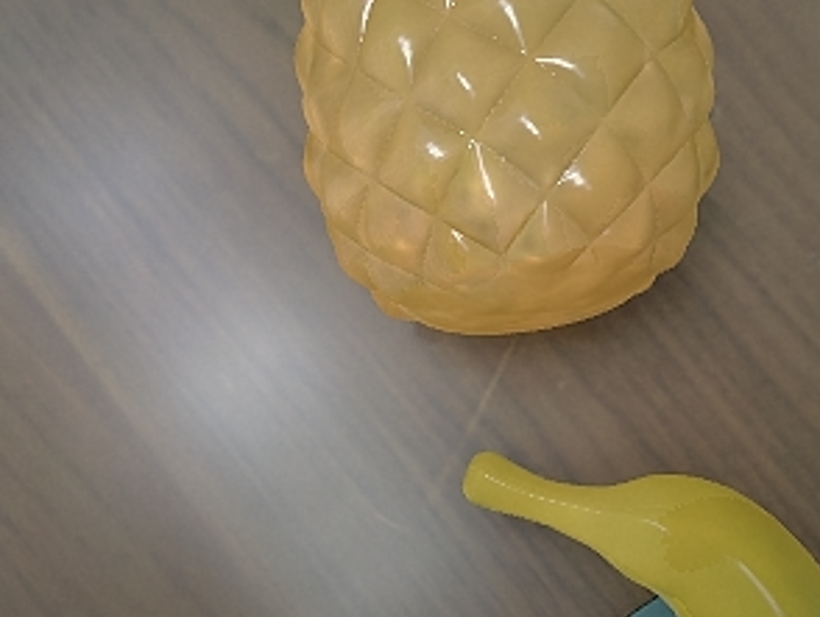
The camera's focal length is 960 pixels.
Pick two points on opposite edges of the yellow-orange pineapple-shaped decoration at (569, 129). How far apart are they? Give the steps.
Actual span ≈ 7.6 cm
Endpoints: (310, 129), (713, 129)
Span in pixels = 713 − 310 = 403 px
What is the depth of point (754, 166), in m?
0.242
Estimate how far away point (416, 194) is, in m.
0.168
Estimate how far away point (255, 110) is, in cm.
24.6
